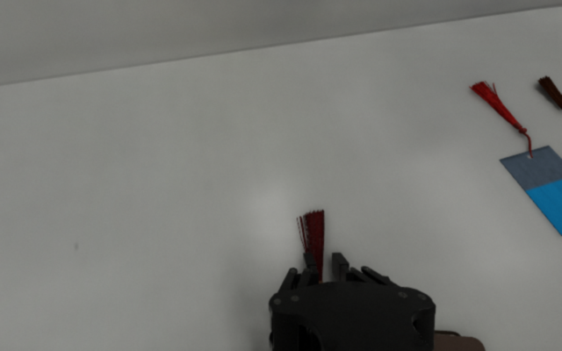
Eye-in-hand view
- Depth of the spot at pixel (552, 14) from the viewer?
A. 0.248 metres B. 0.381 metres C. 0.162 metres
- B
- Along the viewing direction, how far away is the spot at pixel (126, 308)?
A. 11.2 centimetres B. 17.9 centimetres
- B
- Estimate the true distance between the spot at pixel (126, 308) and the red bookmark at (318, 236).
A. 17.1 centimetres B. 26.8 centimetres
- A
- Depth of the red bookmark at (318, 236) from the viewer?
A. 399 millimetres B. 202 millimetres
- B
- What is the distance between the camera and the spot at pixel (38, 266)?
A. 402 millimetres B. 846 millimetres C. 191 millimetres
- C
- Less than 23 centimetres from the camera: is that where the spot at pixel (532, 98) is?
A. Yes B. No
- B
